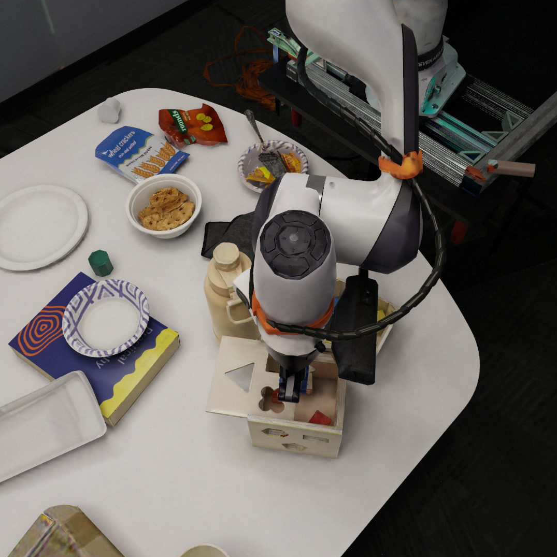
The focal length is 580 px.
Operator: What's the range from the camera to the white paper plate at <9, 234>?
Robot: ~120.7 centimeters
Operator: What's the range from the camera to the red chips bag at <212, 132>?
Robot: ~131.3 centimeters
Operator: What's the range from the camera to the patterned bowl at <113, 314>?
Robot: ~105.6 centimeters
